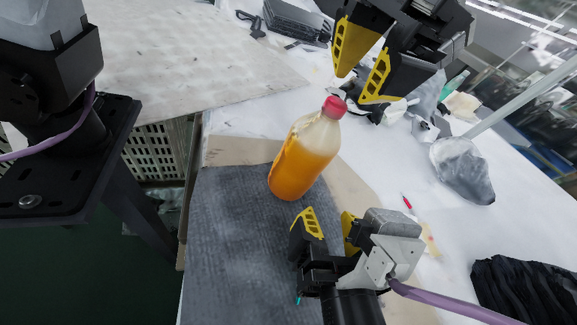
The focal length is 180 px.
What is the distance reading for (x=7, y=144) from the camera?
431mm

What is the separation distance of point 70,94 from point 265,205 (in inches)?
11.15

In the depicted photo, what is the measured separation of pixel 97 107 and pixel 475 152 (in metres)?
0.97

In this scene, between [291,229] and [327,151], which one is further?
[327,151]

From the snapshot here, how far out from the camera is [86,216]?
19.4 centimetres

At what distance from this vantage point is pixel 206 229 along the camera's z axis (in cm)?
29.2

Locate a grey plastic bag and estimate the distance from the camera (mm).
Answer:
[466,170], 558 mm

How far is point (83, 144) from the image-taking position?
21.0cm

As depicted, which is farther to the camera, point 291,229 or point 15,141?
point 15,141

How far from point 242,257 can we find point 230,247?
0.03 metres

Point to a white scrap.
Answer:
[427,131]

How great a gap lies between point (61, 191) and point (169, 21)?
0.78 metres

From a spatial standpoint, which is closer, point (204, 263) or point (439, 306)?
point (439, 306)

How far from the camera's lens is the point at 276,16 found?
0.91 meters

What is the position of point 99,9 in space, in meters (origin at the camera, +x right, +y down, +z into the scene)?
(-0.615, -0.498, 0.577)

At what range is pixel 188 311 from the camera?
23.0 cm

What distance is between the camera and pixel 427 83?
87.7 cm

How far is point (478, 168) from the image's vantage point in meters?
0.56

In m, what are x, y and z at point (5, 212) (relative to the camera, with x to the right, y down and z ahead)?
(-0.268, 0.047, 0.168)

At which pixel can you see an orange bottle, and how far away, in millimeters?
(285, 179), 315 millimeters
